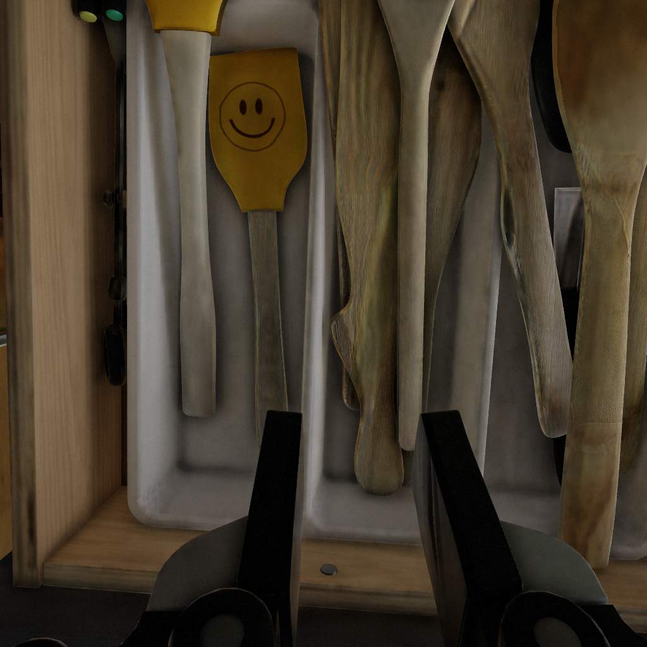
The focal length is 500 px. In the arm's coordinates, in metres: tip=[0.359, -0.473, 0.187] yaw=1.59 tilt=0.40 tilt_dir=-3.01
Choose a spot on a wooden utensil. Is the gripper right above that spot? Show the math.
Wooden utensil: at (484, 36)
Where the gripper would land: (351, 335)
Gap right in the picture ~ 0.060 m
Gap up in the picture ~ 0.141 m
Picture right, in the arm's axes = (cos(yaw), sin(yaw)) = (cos(1.59), sin(1.59)) = (-0.019, 1.000)
Picture up, in the arm's axes = (-sin(yaw), cos(yaw)) = (-1.000, -0.019)
Move = gap right * picture right + gap up * picture up = 0.060 * (-0.019, 1.000) + 0.141 * (-1.000, -0.019) = (-0.142, 0.057) m
Target = tip + move = (0.359, -0.473) + (-0.142, 0.057) = (0.217, -0.416) m
Length of the move = sqrt((-0.142)**2 + 0.057**2) = 0.153 m
Lined up (within 0.02 m)? 0.153 >= 0.02, so no
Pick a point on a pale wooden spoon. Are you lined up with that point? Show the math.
Pale wooden spoon: at (414, 19)
Where the gripper would land: (351, 335)
Gap right in the picture ~ 0.027 m
Gap up in the picture ~ 0.145 m
Picture right, in the arm's axes = (cos(yaw), sin(yaw)) = (cos(1.59), sin(1.59)) = (-0.019, 1.000)
Picture up, in the arm's axes = (-sin(yaw), cos(yaw)) = (-1.000, -0.019)
Move = gap right * picture right + gap up * picture up = 0.027 * (-0.019, 1.000) + 0.145 * (-1.000, -0.019) = (-0.146, 0.024) m
Target = tip + move = (0.359, -0.473) + (-0.146, 0.024) = (0.213, -0.449) m
Length of the move = sqrt((-0.146)**2 + 0.024**2) = 0.148 m
Lined up (within 0.02 m)? 0.148 >= 0.02, so no
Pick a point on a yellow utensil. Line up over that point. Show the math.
Yellow utensil: at (183, 18)
Where the gripper would land: (351, 335)
Gap right in the picture ~ -0.081 m
Gap up in the picture ~ 0.156 m
Picture right, in the arm's axes = (cos(yaw), sin(yaw)) = (cos(1.59), sin(1.59)) = (-0.019, 1.000)
Picture up, in the arm's axes = (-sin(yaw), cos(yaw)) = (-1.000, -0.019)
Move = gap right * picture right + gap up * picture up = -0.081 * (-0.019, 1.000) + 0.156 * (-1.000, -0.019) = (-0.154, -0.084) m
Target = tip + move = (0.359, -0.473) + (-0.154, -0.084) = (0.205, -0.557) m
Length of the move = sqrt((-0.154)**2 + (-0.084)**2) = 0.175 m
Lined up already (within 0.02 m)? 0.175 >= 0.02, so no
